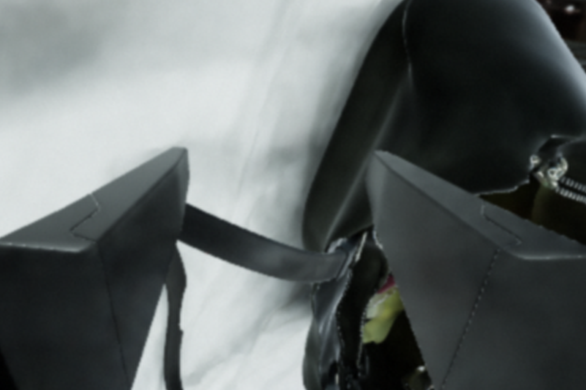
Is pixel (381, 19) inside 45 cm of the manipulator's finger tips? True or false?
Answer: True
How far forward is pixel (49, 15), measured from the fingertips along where the gripper points?
Answer: 5.3 cm
In the wrist camera image, what side-to-side and up-down translation aligns the tool tip with pixel (354, 270)?
Answer: 7.1 cm to the right, 17.4 cm down
Still short of pixel (354, 270) after the jaws advance 9 cm straight ahead? True or false?
Answer: True
